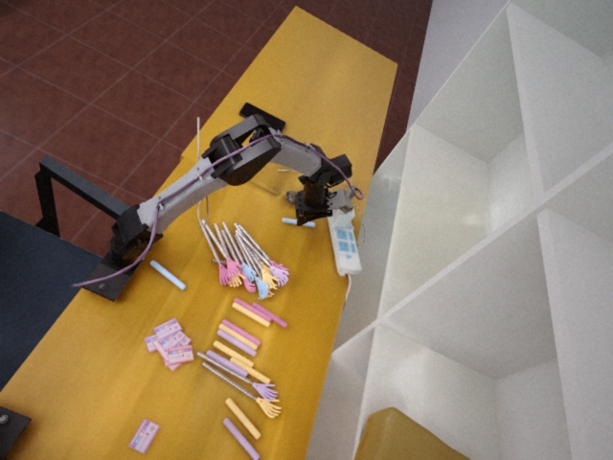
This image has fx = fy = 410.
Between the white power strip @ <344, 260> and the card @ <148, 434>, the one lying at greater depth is the white power strip.
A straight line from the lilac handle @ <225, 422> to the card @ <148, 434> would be 148 mm long.
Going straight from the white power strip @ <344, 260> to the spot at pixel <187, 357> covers 507 mm.
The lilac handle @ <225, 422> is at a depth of 847 mm.
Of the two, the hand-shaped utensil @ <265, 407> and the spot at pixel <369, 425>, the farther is the hand-shaped utensil @ <265, 407>.
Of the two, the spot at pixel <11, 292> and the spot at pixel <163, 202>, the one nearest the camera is the spot at pixel <163, 202>.
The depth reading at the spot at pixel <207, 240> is 1069 mm.
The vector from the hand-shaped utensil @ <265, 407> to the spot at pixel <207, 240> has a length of 437 mm.
